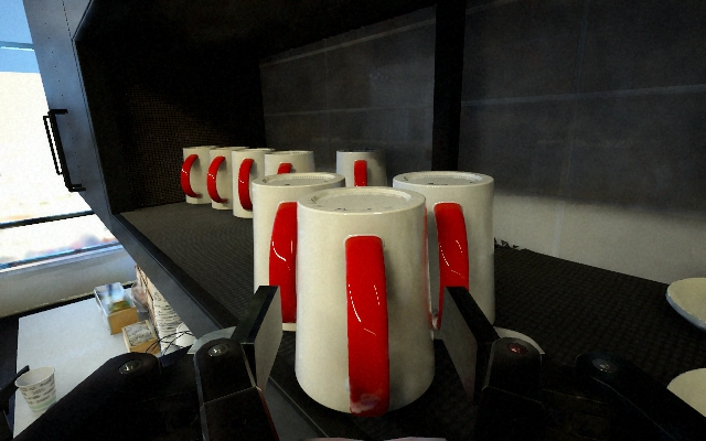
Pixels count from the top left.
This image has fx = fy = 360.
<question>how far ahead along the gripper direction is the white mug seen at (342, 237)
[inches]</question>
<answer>1.4 in or so.</answer>
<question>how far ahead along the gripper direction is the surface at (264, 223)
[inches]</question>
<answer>4.8 in or so.</answer>
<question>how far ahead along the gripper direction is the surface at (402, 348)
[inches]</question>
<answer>1.3 in or so.</answer>
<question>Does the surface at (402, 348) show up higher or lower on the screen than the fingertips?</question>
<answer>The surface at (402, 348) is lower in the photo.</answer>
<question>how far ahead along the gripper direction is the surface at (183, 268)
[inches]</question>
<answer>9.5 in or so.</answer>
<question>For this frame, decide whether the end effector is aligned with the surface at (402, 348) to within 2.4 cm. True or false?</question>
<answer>false</answer>
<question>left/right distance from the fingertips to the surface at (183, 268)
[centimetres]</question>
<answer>19.3 cm to the left, roughly.</answer>
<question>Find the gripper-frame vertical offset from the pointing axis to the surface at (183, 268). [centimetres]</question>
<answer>You'd move 9.0 cm down.</answer>
